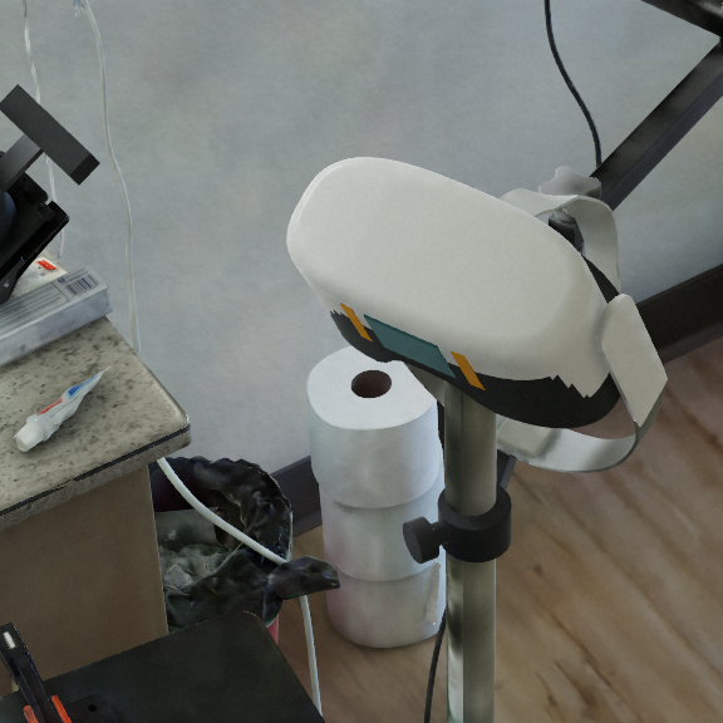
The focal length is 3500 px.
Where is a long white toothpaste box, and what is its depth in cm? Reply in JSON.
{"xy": [39, 309], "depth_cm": 286.9}
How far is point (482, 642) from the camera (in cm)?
212.7
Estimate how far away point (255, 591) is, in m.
3.48
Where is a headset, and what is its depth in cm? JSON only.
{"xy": [406, 250], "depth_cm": 189.5}
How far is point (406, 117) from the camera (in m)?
3.59
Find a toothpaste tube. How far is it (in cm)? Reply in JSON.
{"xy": [53, 413], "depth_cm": 279.3}
